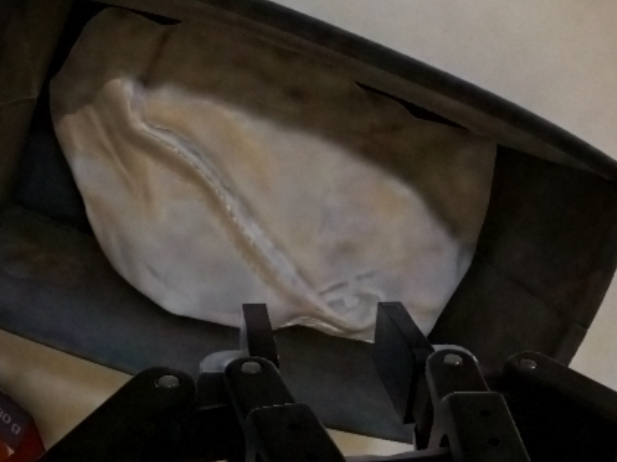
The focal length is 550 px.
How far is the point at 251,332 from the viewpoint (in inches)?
5.59

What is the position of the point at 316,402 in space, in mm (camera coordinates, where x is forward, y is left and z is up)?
(226, -5, -73)

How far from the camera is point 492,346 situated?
0.282m

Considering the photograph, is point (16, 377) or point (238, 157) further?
point (16, 377)

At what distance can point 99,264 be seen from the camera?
10.74 inches

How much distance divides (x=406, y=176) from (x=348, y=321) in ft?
0.257

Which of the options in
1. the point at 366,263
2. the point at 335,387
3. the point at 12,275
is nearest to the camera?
the point at 12,275

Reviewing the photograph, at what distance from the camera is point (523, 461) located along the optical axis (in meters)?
0.083

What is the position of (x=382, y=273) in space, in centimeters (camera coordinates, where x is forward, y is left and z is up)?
(28.6, -3.9, -2.2)

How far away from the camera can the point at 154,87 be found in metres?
0.226

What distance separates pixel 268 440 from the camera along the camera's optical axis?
0.088 metres

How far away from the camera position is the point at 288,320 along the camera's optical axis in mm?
279

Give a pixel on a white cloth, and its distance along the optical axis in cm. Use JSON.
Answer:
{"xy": [184, 194], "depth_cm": 25.5}

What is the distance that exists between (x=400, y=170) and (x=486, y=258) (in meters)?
0.092

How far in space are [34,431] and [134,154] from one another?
219mm

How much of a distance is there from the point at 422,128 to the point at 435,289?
0.294 feet

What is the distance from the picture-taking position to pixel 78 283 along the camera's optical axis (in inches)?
9.60

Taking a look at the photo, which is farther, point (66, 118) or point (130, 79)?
point (66, 118)
